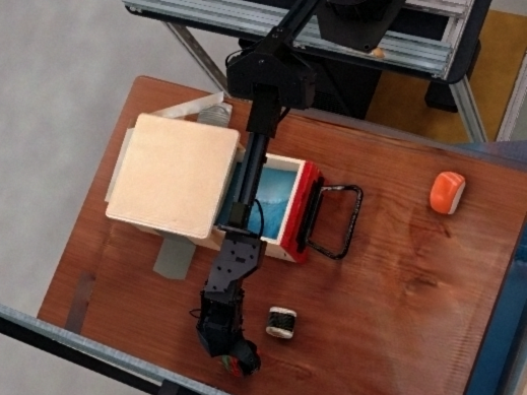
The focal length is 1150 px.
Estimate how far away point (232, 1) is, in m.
1.691
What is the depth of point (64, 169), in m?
2.557
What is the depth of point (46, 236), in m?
2.521
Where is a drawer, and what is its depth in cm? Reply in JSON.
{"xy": [305, 192], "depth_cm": 148.4}
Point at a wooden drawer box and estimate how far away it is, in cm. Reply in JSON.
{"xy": [162, 192], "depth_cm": 153.9}
